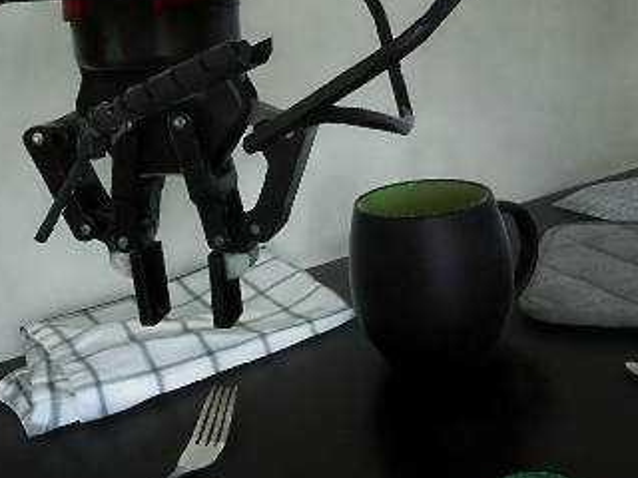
Q: Give me the depth of the black mug at [437, 287]. Measure in centimeters. Use a full sentence.
A: The estimated depth of the black mug at [437, 287] from the camera is 47.3 cm.
Q: distance camera point [38, 355]
Measure in centimeters. Use a full sentence.
A: Measured from the camera, point [38, 355] is 56.8 cm away.
Q: How much more remote from the camera is point [174, 375] than point [204, 78] in centimeters? Use a full sentence.
A: The additional distance from the camera to point [174, 375], beyond point [204, 78], is 29.6 cm.
